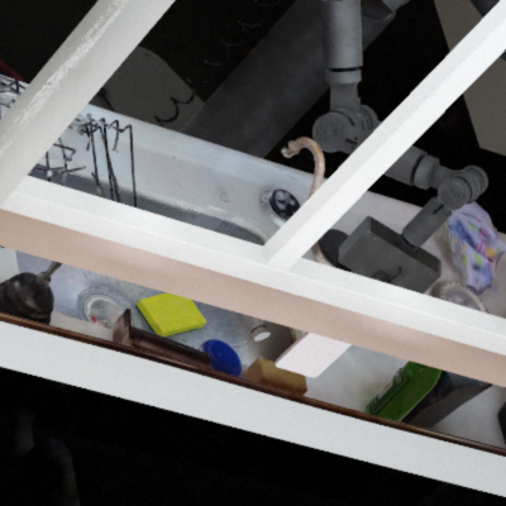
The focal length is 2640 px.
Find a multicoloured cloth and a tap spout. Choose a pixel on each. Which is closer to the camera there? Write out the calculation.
Multicoloured cloth: pixel (473, 251), depth: about 474.2 cm
Tap spout: pixel (319, 158), depth: about 397.7 cm
Comparison: 397.7 < 474.2
Closer: tap spout
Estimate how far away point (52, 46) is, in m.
6.019
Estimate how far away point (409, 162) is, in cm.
434.8
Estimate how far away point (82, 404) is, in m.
5.032
